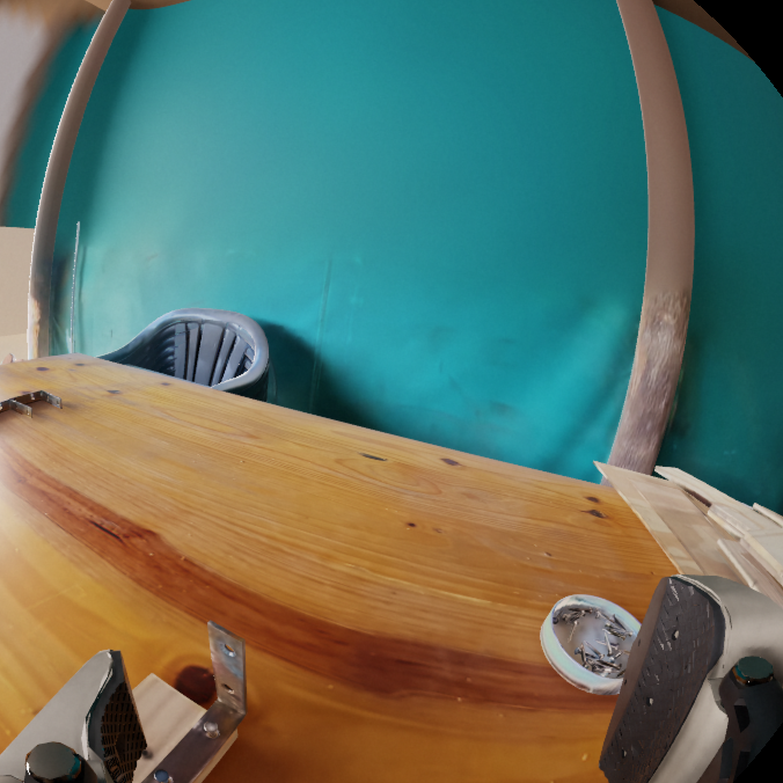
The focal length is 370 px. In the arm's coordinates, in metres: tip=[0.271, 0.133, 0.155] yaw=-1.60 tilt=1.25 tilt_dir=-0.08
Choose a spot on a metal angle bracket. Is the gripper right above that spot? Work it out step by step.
Metal angle bracket: pixel (178, 771)
Where the gripper would land: (334, 773)
Error right in the picture ≈ -0.064 m
Error up in the picture ≈ -0.016 m
Picture right, in the arm's axes = (cos(yaw), sin(yaw)) = (cos(-1.60), sin(-1.60)) = (-0.029, -1.000)
Picture up, in the arm's axes = (-sin(yaw), cos(yaw)) = (1.000, -0.029)
Move = error right · picture right + error up · picture up = -0.064 · (-0.029, -1.000) + (-0.016) · (1.000, -0.029) = (-0.014, 0.064) m
Target = tip + move = (0.271, 0.133) + (-0.014, 0.064) = (0.257, 0.197) m
Distance to move = √((-0.014)² + 0.064²) = 0.066 m
Lined up (within 0.02 m)? 0.066 ≥ 0.02, so no
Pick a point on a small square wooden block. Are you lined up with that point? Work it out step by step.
Small square wooden block: pixel (163, 731)
Where the gripper would land: (334, 773)
Error right in the picture ≈ -0.075 m
Error up in the picture ≈ 0.002 m
Picture right, in the arm's axes = (cos(yaw), sin(yaw)) = (cos(-1.60), sin(-1.60)) = (-0.029, -1.000)
Picture up, in the arm's axes = (-sin(yaw), cos(yaw)) = (1.000, -0.029)
Move = error right · picture right + error up · picture up = -0.075 · (-0.029, -1.000) + 0.002 · (1.000, -0.029) = (0.004, 0.075) m
Target = tip + move = (0.271, 0.133) + (0.004, 0.075) = (0.275, 0.208) m
Distance to move = √(0.004² + 0.075²) = 0.075 m
Lined up (within 0.02 m)? 0.075 ≥ 0.02, so no
